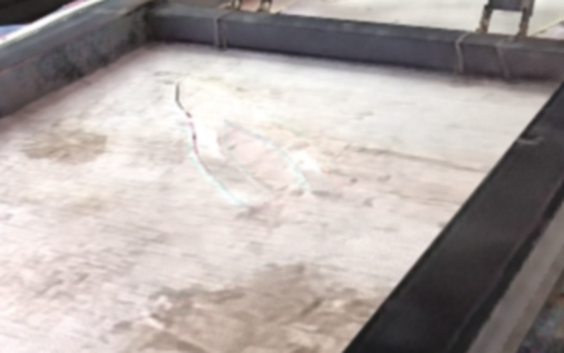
<question>Which is at a greater distance from the camera, the point at (311, 282) or the point at (153, 32)?</question>
<answer>The point at (153, 32) is farther.</answer>
<question>How far from the camera would you say the point at (365, 211) is?</question>
<answer>Looks like 52.4 cm.</answer>
<question>Camera-to-point at (27, 14) range?</question>
<answer>About 104.0 cm from the camera.</answer>
<question>What distance separates the point at (247, 257) from the point at (365, 211)?</question>
<answer>Looks like 6.9 cm.</answer>
<question>How far is the point at (153, 32) to the point at (254, 277)?</question>
<answer>Straight line: 36.3 cm.</answer>
